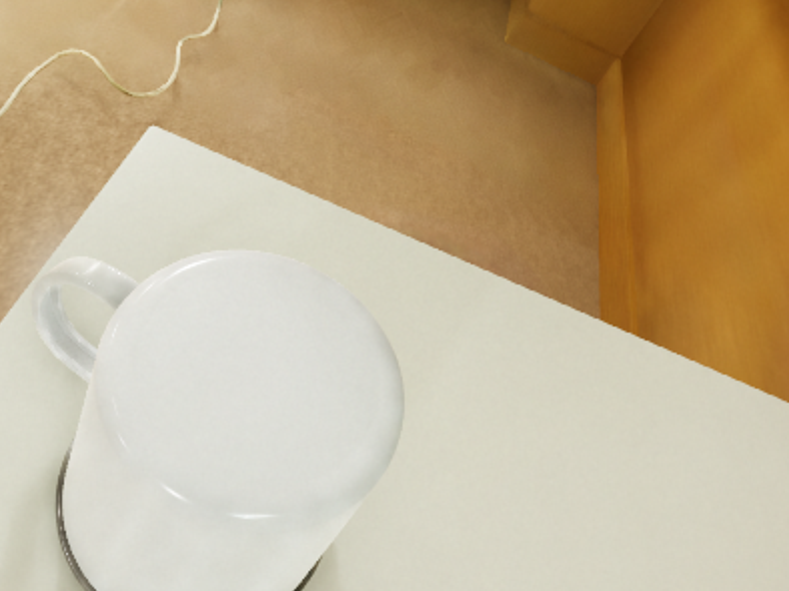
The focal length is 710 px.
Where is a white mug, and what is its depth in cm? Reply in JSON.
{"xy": [237, 415], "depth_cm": 18.4}
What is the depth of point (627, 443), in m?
0.34
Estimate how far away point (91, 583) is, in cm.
22.4
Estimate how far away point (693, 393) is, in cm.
37.8
